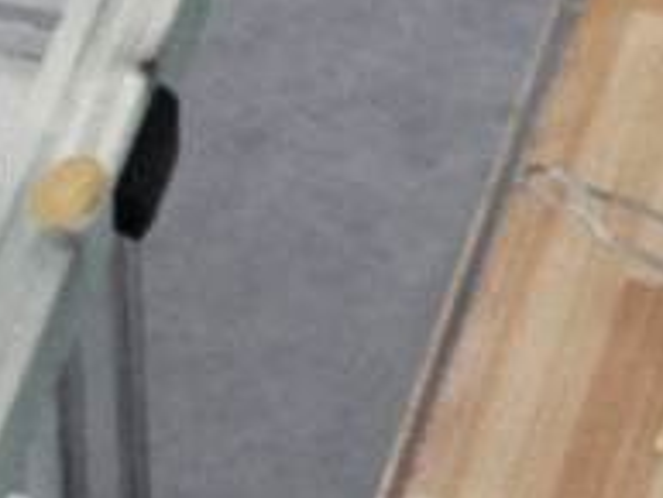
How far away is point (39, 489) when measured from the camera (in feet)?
8.05

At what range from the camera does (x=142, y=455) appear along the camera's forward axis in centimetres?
246.8

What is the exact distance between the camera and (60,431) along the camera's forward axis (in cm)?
243.8

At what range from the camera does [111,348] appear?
2381mm

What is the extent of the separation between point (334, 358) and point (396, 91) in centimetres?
18.0

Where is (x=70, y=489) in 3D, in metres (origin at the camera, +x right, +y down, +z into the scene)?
(-0.106, 0.097, 2.466)

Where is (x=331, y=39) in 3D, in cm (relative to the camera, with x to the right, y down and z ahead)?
(0.0, -10.3, 298.6)

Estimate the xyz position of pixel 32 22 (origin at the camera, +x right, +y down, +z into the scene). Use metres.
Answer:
(-0.111, -0.085, 2.274)

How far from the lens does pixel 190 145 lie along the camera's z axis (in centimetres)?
293.5

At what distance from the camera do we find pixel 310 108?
9.687 feet

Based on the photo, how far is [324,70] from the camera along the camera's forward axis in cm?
297.1

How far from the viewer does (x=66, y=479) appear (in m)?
2.46

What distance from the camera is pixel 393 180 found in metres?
2.92
